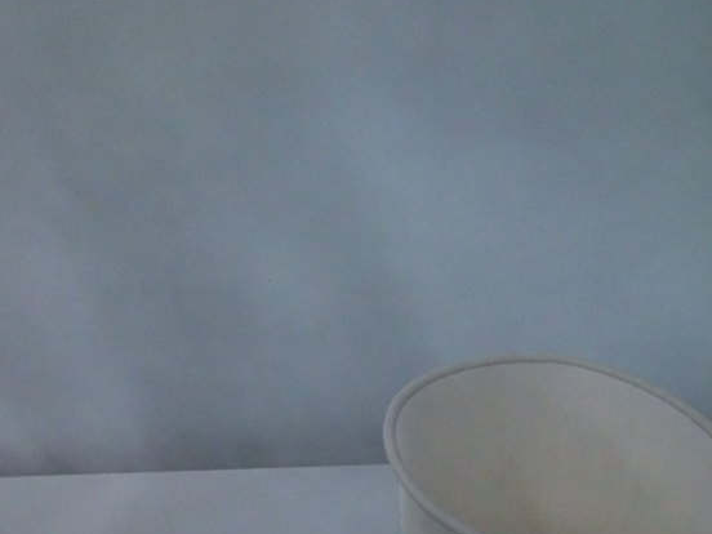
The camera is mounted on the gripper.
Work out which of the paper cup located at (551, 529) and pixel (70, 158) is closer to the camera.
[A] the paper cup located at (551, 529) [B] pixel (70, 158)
A
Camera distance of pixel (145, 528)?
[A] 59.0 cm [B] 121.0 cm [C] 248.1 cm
A
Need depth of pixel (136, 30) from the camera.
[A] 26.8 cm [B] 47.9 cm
B
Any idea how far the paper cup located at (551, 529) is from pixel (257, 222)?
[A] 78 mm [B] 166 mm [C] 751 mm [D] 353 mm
D
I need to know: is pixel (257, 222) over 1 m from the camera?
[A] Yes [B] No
B
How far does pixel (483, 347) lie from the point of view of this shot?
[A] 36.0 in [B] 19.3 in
B
